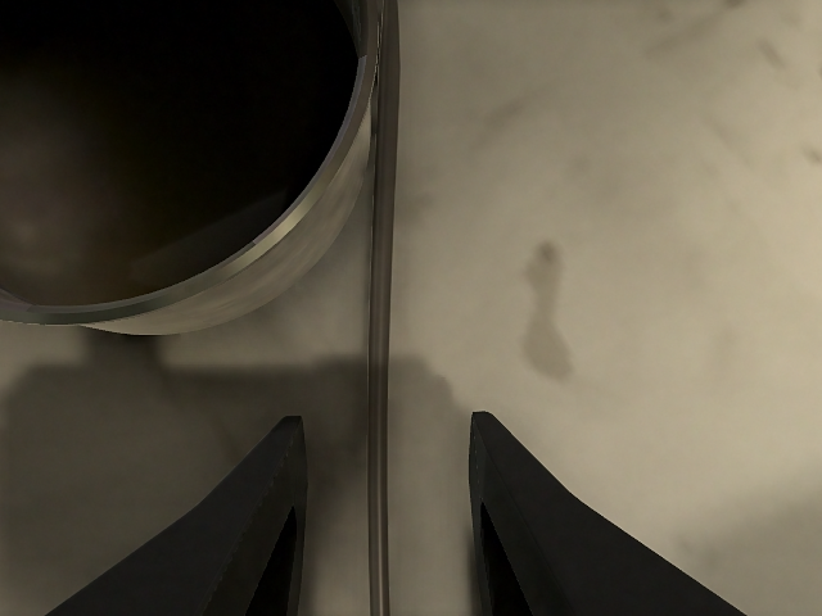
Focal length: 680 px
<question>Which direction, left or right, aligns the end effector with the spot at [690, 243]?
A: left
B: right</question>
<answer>B: right</answer>
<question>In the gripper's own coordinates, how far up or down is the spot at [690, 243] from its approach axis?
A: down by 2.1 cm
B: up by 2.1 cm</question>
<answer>B: up by 2.1 cm</answer>
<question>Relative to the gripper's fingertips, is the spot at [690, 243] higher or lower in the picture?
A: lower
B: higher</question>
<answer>B: higher</answer>
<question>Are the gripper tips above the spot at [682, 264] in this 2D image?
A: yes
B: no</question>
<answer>B: no</answer>
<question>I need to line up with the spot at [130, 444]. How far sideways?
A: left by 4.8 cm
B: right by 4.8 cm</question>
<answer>A: left by 4.8 cm</answer>
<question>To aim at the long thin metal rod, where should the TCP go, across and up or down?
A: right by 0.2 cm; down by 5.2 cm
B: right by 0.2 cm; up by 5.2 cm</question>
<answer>B: right by 0.2 cm; up by 5.2 cm</answer>
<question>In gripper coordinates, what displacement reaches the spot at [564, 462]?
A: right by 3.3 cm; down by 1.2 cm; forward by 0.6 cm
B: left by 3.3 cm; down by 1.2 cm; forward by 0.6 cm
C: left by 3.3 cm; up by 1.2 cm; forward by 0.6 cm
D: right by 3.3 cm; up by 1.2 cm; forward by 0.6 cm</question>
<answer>A: right by 3.3 cm; down by 1.2 cm; forward by 0.6 cm</answer>
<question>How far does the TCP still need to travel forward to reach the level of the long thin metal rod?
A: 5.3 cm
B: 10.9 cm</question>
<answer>A: 5.3 cm</answer>
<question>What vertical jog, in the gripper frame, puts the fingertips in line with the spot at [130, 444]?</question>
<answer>Down by 0.8 cm</answer>
